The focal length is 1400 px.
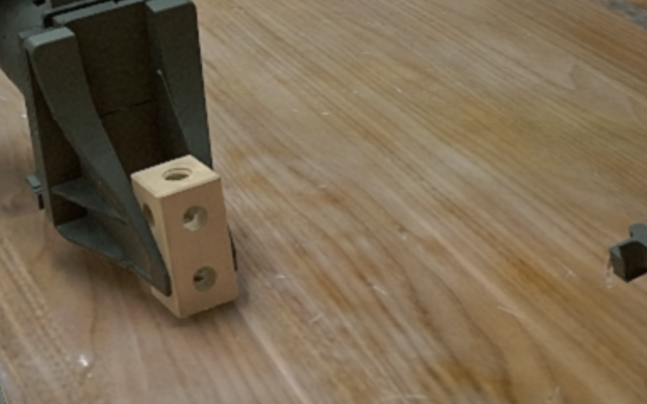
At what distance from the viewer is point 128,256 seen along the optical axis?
625mm

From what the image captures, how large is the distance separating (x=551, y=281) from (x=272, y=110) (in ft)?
0.800

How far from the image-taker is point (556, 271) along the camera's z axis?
2.096ft

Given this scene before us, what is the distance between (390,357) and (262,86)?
1.007ft

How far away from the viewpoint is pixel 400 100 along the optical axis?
0.822 metres

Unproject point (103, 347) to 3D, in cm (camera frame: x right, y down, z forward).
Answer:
(-9.4, 6.2, 59.4)

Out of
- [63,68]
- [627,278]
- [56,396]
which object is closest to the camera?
[627,278]

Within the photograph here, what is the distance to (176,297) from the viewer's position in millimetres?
604

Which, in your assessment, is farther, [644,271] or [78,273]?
[78,273]

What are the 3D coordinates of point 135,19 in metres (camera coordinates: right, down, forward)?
(-0.084, -0.082, 0.625)

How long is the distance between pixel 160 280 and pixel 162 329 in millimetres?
22

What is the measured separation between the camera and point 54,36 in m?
0.598

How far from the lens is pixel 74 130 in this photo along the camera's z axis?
23.78 inches

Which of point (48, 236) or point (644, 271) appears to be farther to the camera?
point (48, 236)

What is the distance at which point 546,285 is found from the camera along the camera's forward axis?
629 mm

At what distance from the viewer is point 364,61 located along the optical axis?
879 mm

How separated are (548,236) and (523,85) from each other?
18.8 cm

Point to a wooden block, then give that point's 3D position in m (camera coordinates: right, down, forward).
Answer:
(172, 192), at (-0.063, -0.004, 0.585)
